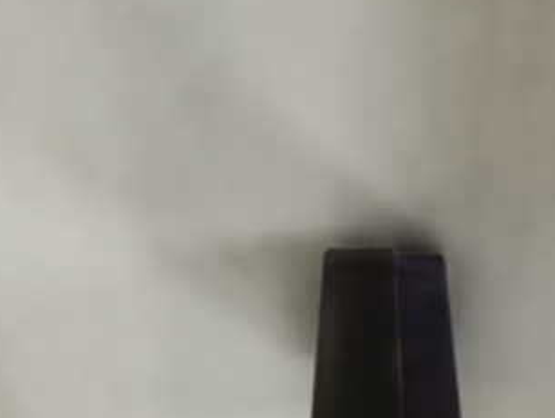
the depth at point (109, 371) (cm)?
12.1
In this picture, how far from the camera is point (87, 221) (cm)?
10.9
4.2 centimeters: is point (375, 266) farther than that from the camera? Return a boolean.
True
